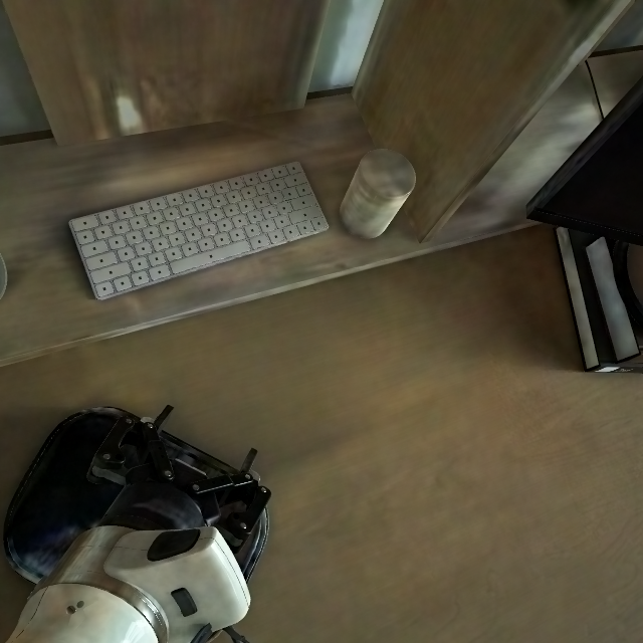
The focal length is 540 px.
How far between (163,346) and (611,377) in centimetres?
56.0

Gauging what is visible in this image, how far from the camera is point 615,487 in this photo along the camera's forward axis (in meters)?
0.64

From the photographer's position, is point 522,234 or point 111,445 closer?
point 111,445

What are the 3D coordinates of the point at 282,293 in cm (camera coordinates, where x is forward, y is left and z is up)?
(63.5, 4.6, 3.3)

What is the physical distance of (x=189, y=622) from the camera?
33.7cm

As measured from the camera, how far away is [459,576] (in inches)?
22.37

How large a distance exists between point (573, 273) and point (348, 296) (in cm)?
31.2

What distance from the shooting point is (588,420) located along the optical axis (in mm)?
664

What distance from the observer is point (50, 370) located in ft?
1.81

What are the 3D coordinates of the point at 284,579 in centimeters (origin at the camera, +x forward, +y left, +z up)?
(53.2, 3.6, -25.6)

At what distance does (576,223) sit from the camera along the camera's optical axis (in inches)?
21.58

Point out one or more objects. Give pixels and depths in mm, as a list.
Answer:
- white keyboard (154, 254): 589 mm
- cylinder (385, 184): 579 mm

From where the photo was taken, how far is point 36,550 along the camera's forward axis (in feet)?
1.53

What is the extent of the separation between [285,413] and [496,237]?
379mm

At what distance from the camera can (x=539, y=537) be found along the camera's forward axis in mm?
601

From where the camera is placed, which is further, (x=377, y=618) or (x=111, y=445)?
(x=377, y=618)

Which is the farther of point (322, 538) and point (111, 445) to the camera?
point (322, 538)

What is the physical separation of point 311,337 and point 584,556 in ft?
1.29
